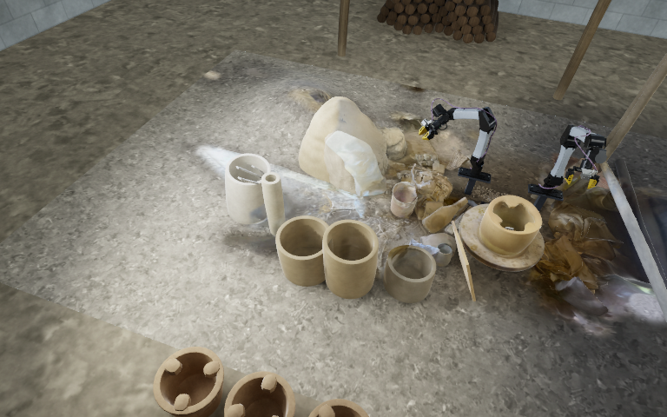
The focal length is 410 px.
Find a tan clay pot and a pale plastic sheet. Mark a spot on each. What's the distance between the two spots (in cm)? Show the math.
Tan clay pot: at (519, 219), depth ≈ 228.7 cm
Pale plastic sheet: at (343, 142), depth ≈ 257.4 cm
Gap across the image ≈ 108.6 cm
Depth gap = 257.4 - 228.7 = 28.7 cm
Total distance = √(gap across the image² + depth gap²) = √(108.6² + 28.7²) = 112.3 cm
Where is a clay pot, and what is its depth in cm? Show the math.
Location: (351, 237)
Edges: (323, 259), (377, 259)
Size in the image = 377 - 323 = 54 px
Real size ≈ 26.8 cm
Depth = focal length · real size / size in the image = 410 · 26.8 / 54 = 203.5 cm
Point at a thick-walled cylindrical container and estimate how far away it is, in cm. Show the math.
Location: (413, 274)
Edges: (402, 302), (416, 245)
Size in the image = √((416 - 402)² + (302 - 245)²) = 59 px
Real size ≈ 30.9 cm
Depth = focal length · real size / size in the image = 410 · 30.9 / 59 = 214.7 cm
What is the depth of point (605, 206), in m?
2.793
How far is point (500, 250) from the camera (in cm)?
219.0
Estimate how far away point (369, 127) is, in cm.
280.2
